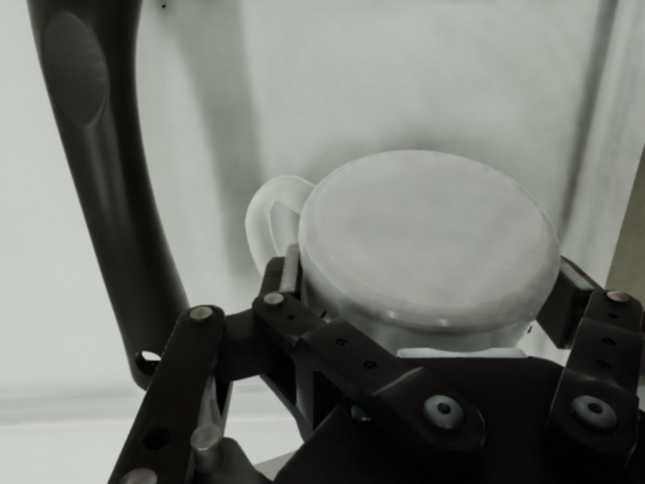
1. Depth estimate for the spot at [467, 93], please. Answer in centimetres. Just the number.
19.6
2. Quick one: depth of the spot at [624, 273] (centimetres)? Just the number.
109.7
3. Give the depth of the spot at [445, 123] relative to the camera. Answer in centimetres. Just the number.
20.4
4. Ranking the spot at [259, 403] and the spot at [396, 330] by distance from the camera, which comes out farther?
spot at [259, 403]
